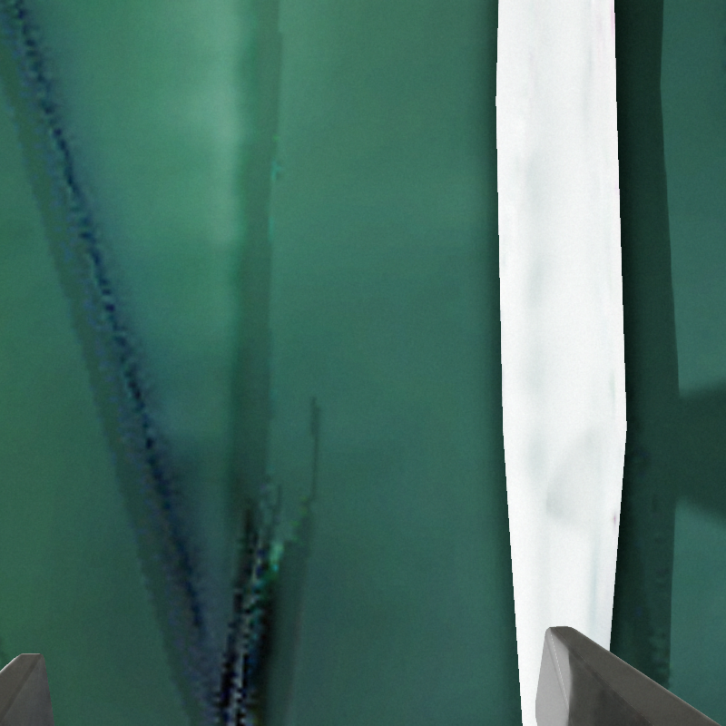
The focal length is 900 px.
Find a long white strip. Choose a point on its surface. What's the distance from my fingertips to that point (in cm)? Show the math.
Where the fingertips would meet: at (292, 681), depth ≈ 11.1 cm
Long white strip: at (573, 52), depth ≈ 16.6 cm
Forward = object depth - fingertip depth = 16.6 - 11.1 = 5.5 cm
Right of the fingertips ≈ 5.4 cm
Down from the fingertips ≈ -9.6 cm
Total distance = sqrt(forward^2 + right^2 + down^2) = sqrt(5.5^2 + 5.4^2 + (-9.6)^2) = 12.3 cm
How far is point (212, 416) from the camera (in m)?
0.179
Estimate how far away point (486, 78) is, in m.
0.178
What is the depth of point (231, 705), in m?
0.181
